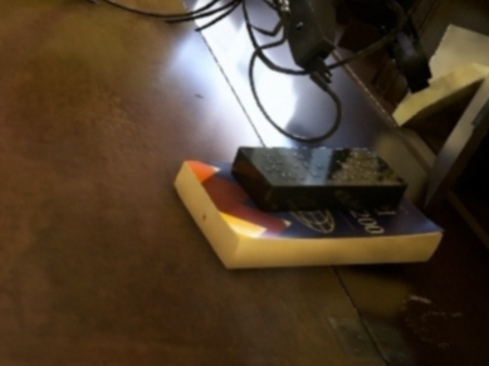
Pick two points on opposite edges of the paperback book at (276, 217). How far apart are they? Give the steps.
Physical span ≈ 20.2 cm
Edges: (189, 214), (433, 223)
Span in pixels = √((433 - 189)² + (223 - 214)²) = 244 px
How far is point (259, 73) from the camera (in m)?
1.01
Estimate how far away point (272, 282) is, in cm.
64.4
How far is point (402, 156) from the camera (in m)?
0.98
